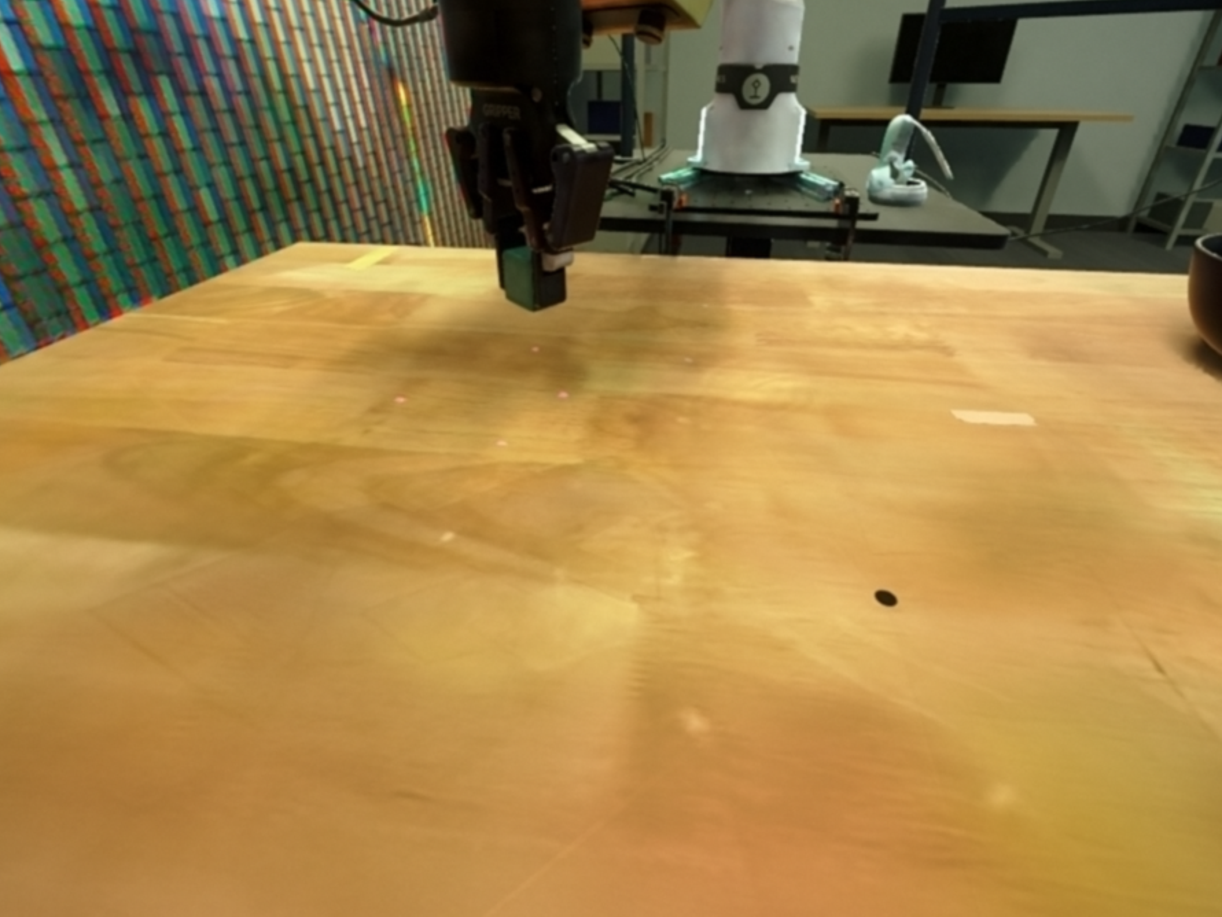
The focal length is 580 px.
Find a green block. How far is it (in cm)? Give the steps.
Pixel: (519, 275)
Endpoints: (514, 248), (525, 308)
Size in the image = sqrt((525 - 514)^2 + (308 - 248)^2) = 61 px
Actual size ≈ 4.1 cm
Depth = focal length * actual size / size in the image = 580 * 4.1 / 61 = 39.0 cm
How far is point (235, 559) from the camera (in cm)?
22.8
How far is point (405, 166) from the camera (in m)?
1.232
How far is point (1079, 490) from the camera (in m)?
0.265
